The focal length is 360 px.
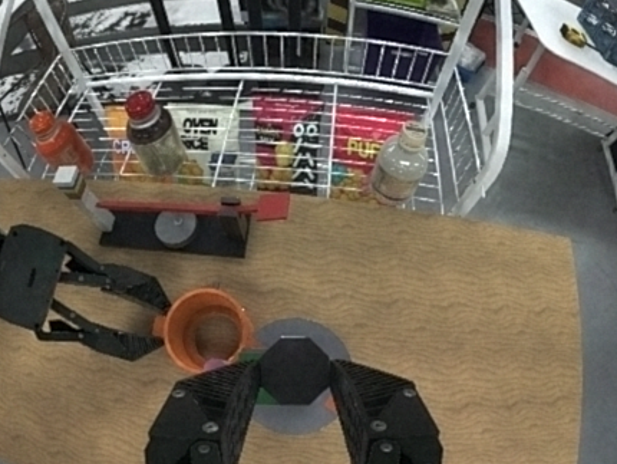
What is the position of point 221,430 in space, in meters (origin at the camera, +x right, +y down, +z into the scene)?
(-0.026, 0.060, 0.095)

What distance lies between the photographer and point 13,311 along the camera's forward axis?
0.20 m

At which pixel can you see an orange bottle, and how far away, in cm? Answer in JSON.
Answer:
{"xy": [62, 134], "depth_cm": 41.1}

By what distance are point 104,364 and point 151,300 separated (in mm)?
102

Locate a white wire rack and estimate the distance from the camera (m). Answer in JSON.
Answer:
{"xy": [491, 171], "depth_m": 0.363}

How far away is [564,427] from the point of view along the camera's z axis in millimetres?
296

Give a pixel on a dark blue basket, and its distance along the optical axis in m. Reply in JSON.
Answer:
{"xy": [614, 50], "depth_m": 0.876}

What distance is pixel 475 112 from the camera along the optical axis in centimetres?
175.5

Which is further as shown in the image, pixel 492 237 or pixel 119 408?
pixel 492 237

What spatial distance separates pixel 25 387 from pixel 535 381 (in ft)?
1.92

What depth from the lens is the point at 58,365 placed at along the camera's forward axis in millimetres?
308

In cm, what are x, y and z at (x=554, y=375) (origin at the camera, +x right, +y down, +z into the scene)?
(28.7, 15.8, 32.2)

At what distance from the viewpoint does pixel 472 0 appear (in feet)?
1.29

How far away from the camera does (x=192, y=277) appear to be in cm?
35.8

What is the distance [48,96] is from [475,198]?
5.900 ft

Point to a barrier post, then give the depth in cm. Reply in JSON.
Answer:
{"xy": [157, 6], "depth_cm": 128.4}

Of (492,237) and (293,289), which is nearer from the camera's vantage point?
(293,289)

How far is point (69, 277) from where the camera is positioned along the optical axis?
24.8cm

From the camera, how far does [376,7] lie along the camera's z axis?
1.40 m

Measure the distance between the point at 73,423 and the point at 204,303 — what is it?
20.4 centimetres

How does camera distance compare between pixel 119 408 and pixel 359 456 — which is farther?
pixel 119 408
